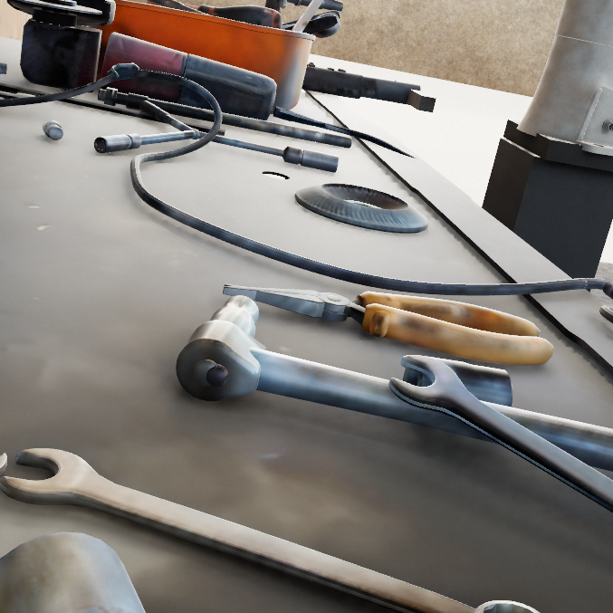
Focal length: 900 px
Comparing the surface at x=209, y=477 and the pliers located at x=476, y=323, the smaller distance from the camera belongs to the surface at x=209, y=477.
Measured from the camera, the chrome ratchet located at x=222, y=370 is 33.7 centimeters away.
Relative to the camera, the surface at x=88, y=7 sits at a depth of 101.4 centimeters.
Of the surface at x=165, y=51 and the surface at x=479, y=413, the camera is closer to the surface at x=479, y=413.
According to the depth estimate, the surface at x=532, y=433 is 32.8 centimeters from the camera.
